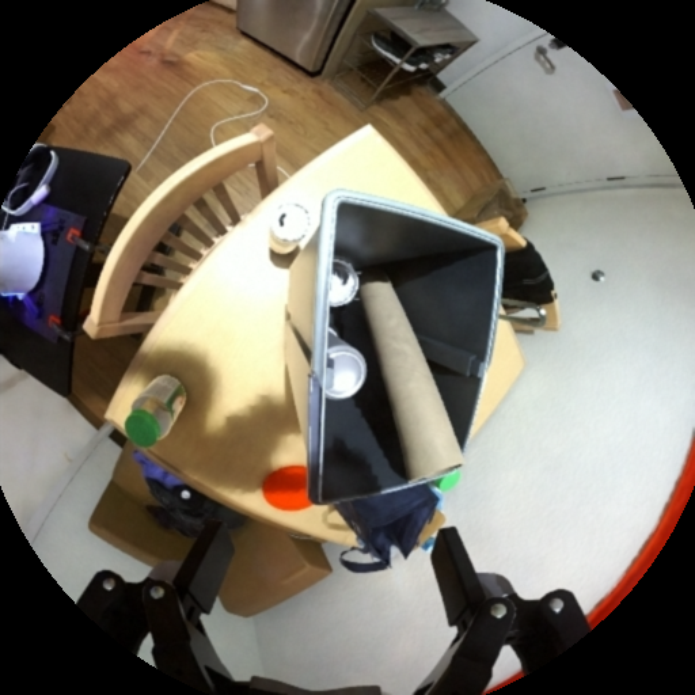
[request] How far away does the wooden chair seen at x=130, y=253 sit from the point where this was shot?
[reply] Its depth is about 29.1 cm.
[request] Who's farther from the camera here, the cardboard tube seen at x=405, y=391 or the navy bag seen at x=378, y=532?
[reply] The navy bag is farther.
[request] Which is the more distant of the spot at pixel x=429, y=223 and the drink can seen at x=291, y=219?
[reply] I think the drink can seen at x=291, y=219.
